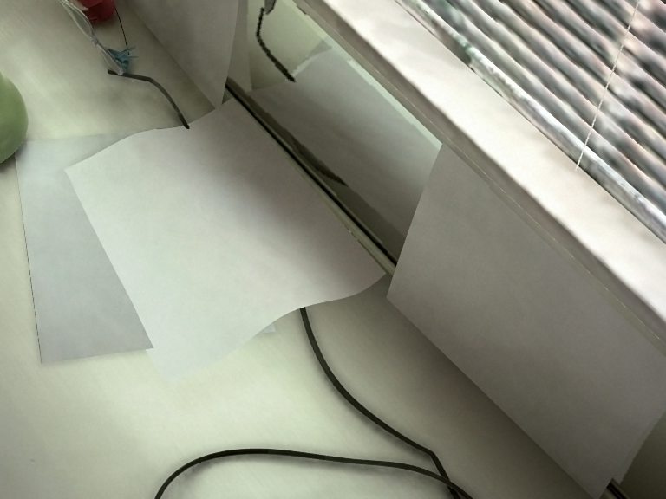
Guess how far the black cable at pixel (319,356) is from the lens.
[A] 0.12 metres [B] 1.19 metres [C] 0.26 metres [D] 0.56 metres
B

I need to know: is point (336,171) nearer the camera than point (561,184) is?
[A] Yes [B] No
B

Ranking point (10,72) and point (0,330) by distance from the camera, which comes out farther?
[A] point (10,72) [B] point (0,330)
A

